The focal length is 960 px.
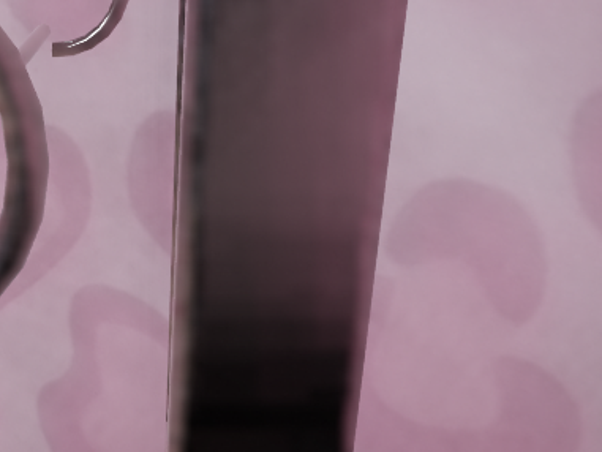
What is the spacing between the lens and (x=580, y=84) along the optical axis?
19.0 cm

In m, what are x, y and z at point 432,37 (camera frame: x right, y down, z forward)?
(0.027, -0.039, 0.201)

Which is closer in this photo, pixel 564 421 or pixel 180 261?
pixel 180 261

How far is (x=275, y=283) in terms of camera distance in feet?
0.18

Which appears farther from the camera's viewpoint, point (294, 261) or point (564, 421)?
point (564, 421)

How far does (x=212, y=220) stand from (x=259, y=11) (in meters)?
0.01

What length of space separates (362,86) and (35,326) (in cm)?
24.5

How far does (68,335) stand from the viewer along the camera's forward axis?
27.4 cm

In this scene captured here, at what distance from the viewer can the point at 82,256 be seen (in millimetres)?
263

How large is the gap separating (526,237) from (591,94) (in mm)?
33

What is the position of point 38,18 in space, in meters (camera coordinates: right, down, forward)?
(-0.069, -0.055, 0.247)

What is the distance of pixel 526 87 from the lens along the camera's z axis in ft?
0.64

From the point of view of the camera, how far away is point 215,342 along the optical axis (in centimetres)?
5.5

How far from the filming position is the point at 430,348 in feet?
0.73

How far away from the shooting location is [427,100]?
0.20 meters
